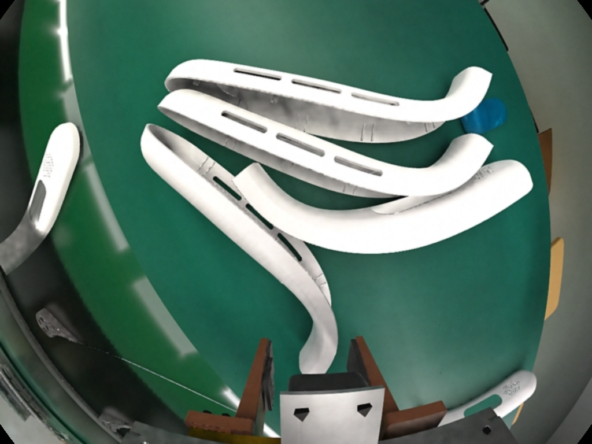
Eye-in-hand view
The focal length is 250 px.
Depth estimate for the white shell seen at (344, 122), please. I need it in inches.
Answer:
5.9 inches.
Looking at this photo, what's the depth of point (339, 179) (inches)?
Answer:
4.4 inches.
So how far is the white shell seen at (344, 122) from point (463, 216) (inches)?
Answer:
3.7 inches.
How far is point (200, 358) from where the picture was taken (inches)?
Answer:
8.8 inches.
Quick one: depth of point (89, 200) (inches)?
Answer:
7.3 inches.
